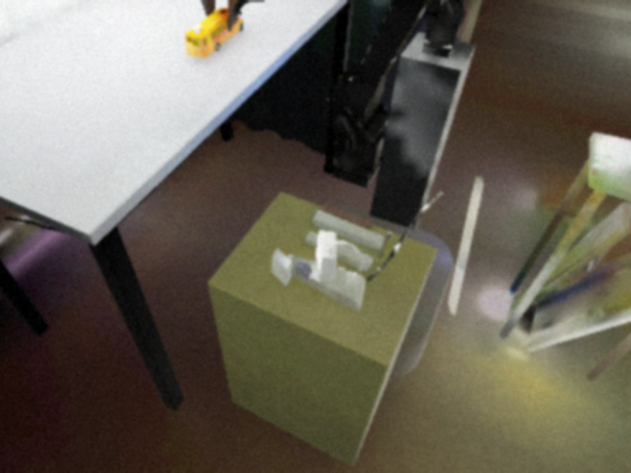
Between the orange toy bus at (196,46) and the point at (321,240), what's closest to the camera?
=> the point at (321,240)
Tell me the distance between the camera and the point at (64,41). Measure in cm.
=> 105.2 centimeters
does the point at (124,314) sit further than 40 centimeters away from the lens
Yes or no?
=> yes
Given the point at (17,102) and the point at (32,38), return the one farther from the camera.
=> the point at (32,38)
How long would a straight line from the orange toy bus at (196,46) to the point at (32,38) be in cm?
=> 42.0 centimeters
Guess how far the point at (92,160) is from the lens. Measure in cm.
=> 77.1 centimeters
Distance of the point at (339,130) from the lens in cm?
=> 68.5 centimeters
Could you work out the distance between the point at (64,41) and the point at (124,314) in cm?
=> 66.1 centimeters
